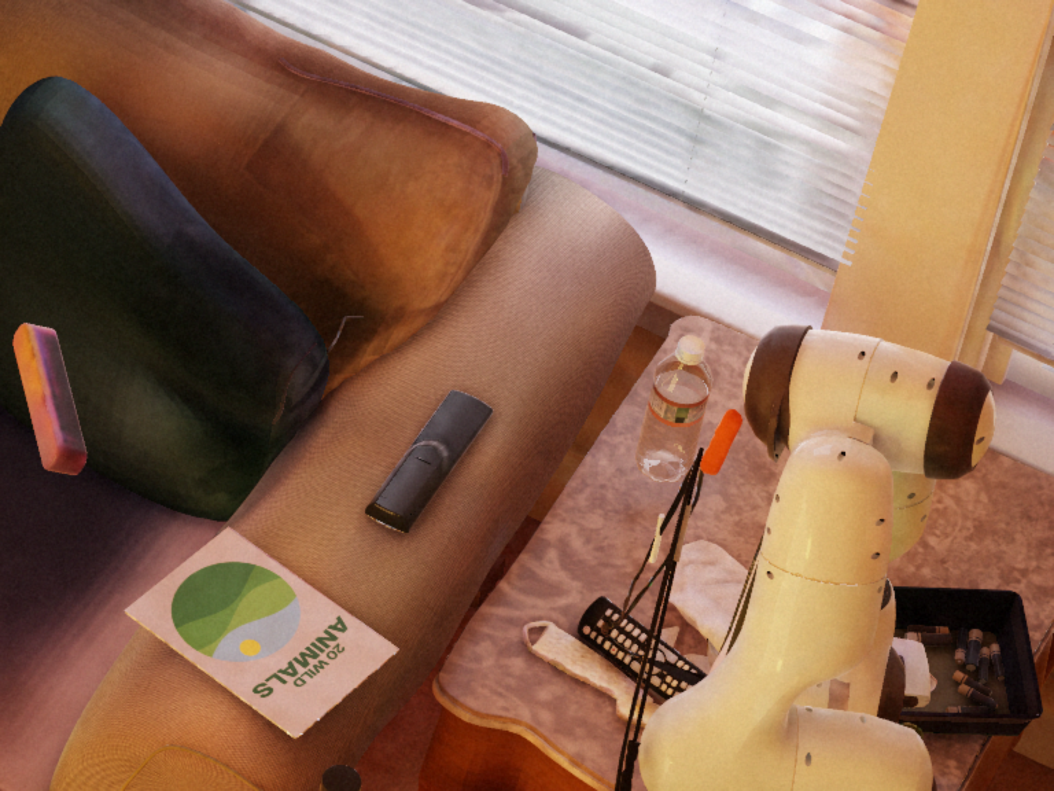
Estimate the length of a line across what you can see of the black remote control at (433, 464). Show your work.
Actual size ≈ 4.9 cm
Edge pixels: (410, 447), (448, 475)
Apparent size = √((448 − 410)² + (475 − 447)²) = 47 px
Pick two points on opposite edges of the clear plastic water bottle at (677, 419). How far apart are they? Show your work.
Actual size ≈ 6.3 cm
Edge pixels: (645, 411), (701, 425)
Apparent size = √((701 − 645)² + (425 − 411)²) = 58 px
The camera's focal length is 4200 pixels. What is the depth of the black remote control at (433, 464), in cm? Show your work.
Depth = focal length × actual size / apparent size = 4200 × 4.9 / 47 = 437.9 cm
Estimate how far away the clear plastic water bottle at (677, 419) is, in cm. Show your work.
Depth = focal length × actual size / apparent size = 4200 × 6.3 / 58 = 456.2 cm
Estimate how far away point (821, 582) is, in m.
3.56
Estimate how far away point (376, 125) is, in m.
4.49
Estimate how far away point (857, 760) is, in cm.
361.8
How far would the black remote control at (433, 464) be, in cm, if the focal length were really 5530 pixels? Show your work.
Depth = focal length × actual size / apparent size = 5530 × 4.9 / 47 = 576.5 cm
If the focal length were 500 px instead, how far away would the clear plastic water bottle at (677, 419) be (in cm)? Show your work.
Depth = focal length × actual size / apparent size = 500 × 6.3 / 58 = 54.3 cm
